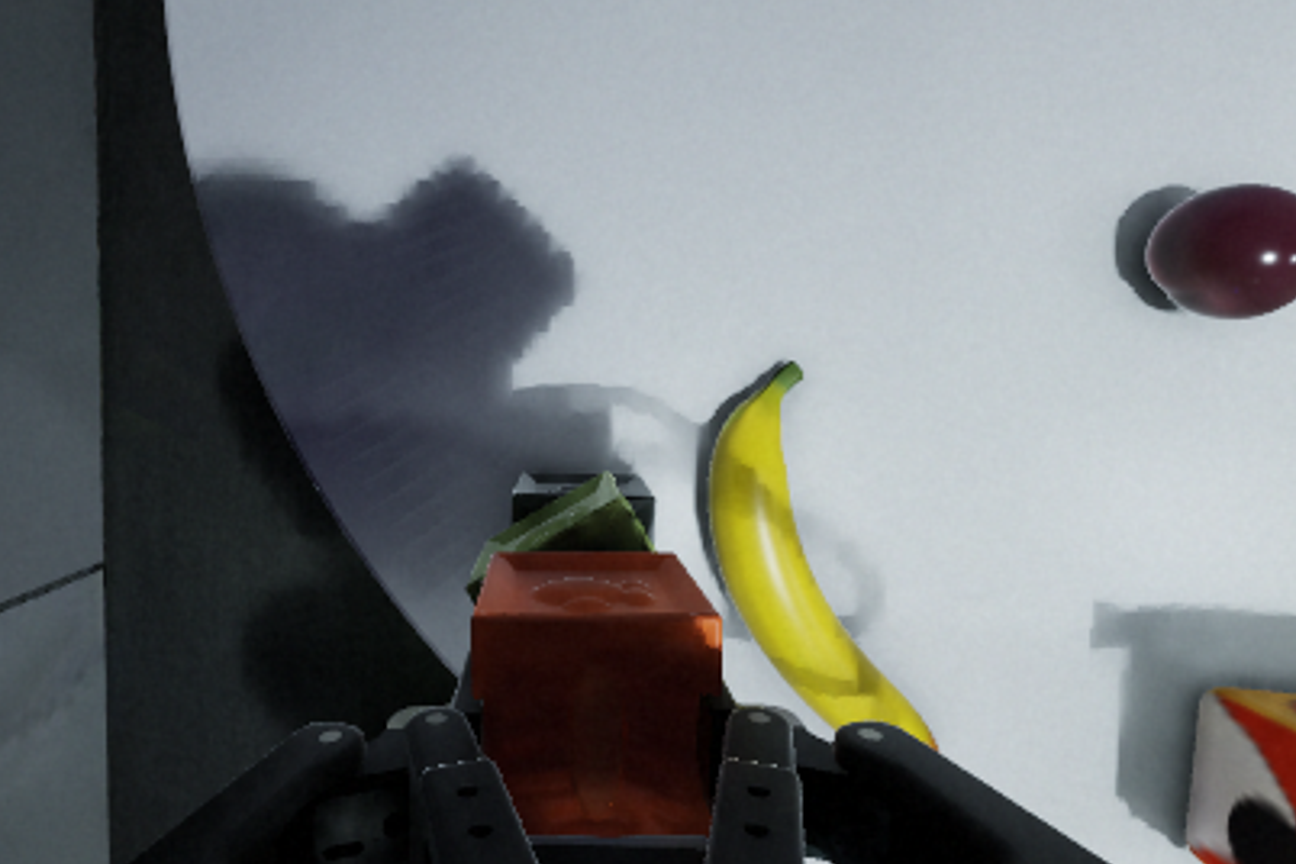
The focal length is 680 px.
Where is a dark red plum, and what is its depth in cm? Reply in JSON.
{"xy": [1236, 246], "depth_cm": 26.0}
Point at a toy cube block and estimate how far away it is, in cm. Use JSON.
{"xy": [1265, 778], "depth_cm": 27.5}
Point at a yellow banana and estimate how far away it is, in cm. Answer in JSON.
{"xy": [791, 643], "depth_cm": 27.5}
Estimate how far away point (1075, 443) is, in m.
0.306
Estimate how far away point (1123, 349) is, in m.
0.305
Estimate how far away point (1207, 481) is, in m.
0.306
